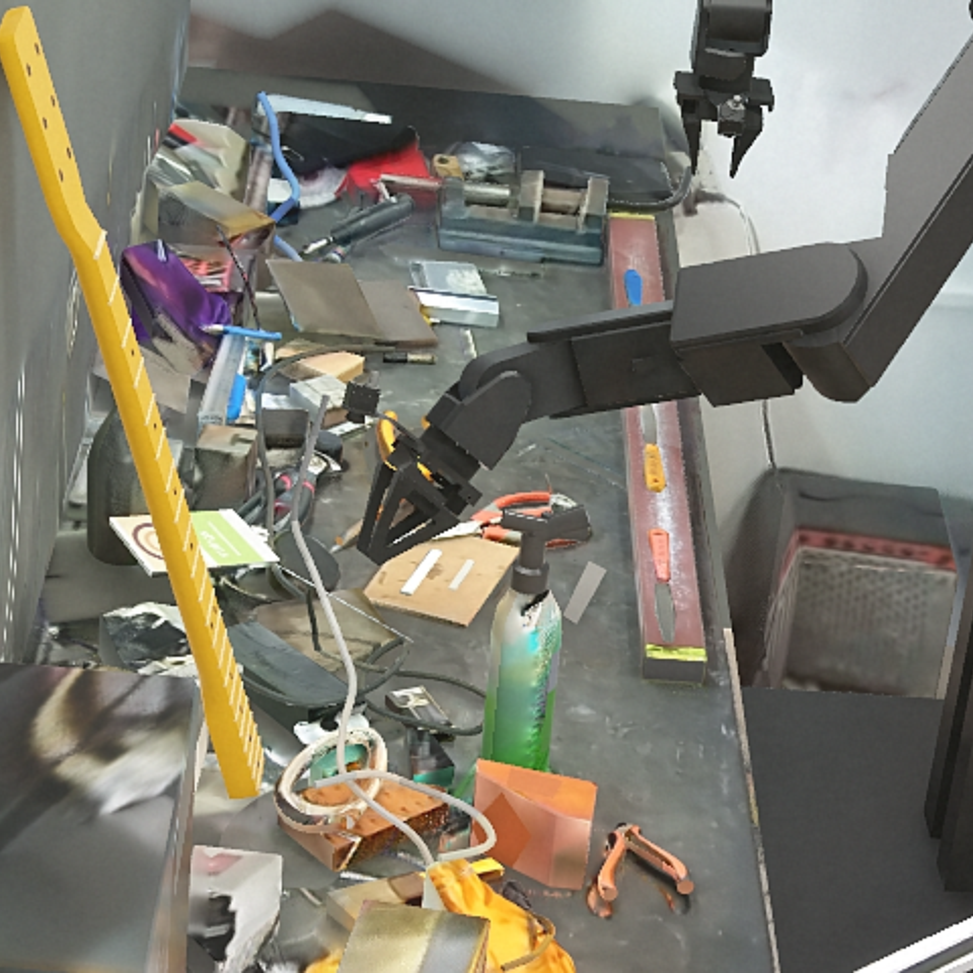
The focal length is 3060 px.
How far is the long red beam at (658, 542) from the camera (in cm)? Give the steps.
True span: about 5.7 cm
Endpoints: (632, 545), (693, 540)
Span in the image = sqrt((693 - 632)^2 + (545 - 540)^2) = 61 px
Distance = focal length * true span / span in the image = 3060 * 5.7 / 61 = 285.9 cm
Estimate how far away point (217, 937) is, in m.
2.188
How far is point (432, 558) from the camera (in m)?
2.727
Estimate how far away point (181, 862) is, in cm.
197.0
